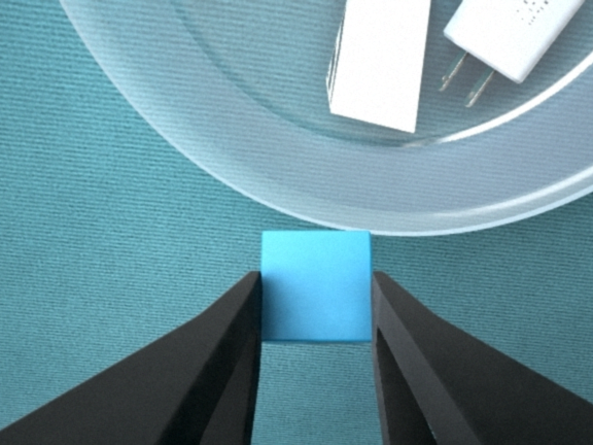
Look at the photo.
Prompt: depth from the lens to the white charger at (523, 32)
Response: Approximately 15.9 centimeters.

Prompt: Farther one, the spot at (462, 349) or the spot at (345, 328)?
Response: The spot at (345, 328).

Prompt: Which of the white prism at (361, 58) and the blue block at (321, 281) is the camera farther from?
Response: The white prism.

